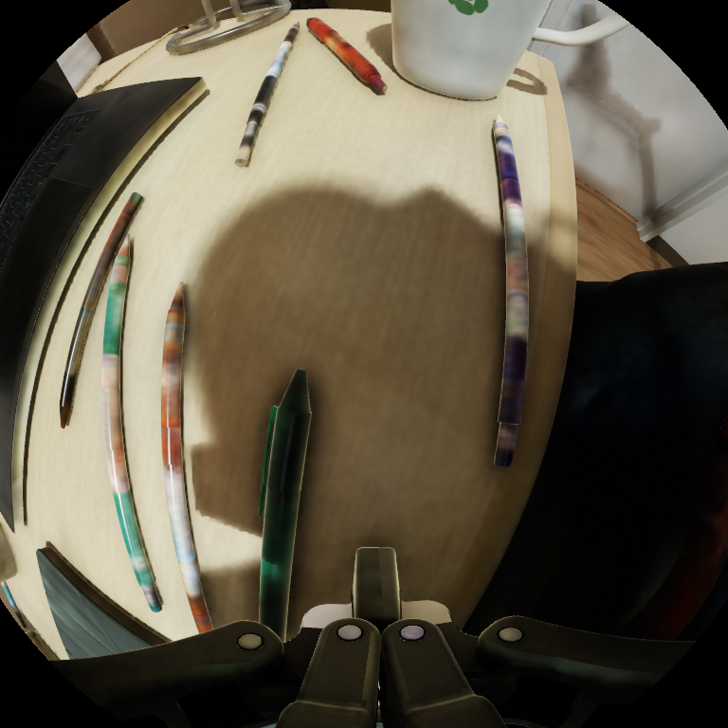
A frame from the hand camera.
From this vantage point, how far off is the dark pencil at column 87, row 306?
(A) 0.211m
(B) 0.069m
(C) 0.101m
(D) 0.146m
(C)

Tell me the distance from the camera to the surface at column 501, row 439.
(A) 0.198m
(B) 0.096m
(C) 0.046m
(B)

distance from camera to the red pen at column 356, row 65?
(A) 0.220m
(B) 0.111m
(C) 0.437m
(B)

Which is closer to where the photo was taken from, the black-and-white pen at column 278, row 64 or the multicoloured pencil at column 507, row 412?
(A) the multicoloured pencil
(B) the black-and-white pen
(A)

How far is the banded pencil at column 173, row 376 from where the picture was taken?
(A) 0.183m
(B) 0.652m
(C) 0.097m
(D) 0.346m
(C)

So how far away from us is the green pen at column 294, row 410 in this picture?
(A) 0.171m
(B) 0.092m
(B)

What's the distance from my viewpoint to the surface at column 583, row 510?
(A) 0.077m
(B) 0.036m
(A)

How far apart are the multicoloured pencil at column 507, row 412 and the red pen at column 356, row 65 in real space, point to point?
(A) 0.097m
(B) 0.817m
(C) 0.197m
(D) 0.401m
(C)

